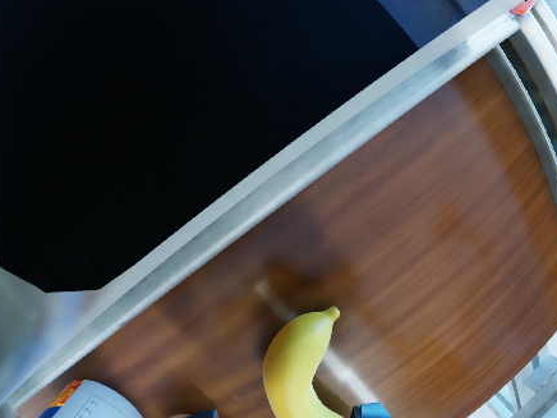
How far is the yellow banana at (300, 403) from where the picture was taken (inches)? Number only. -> 4.2
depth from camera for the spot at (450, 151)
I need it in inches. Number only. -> 5.0
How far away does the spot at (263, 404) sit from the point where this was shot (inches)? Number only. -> 5.3
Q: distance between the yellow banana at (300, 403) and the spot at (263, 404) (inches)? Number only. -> 1.6
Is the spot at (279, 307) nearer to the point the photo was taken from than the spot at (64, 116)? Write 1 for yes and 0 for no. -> 0
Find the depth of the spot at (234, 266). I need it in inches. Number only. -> 5.0
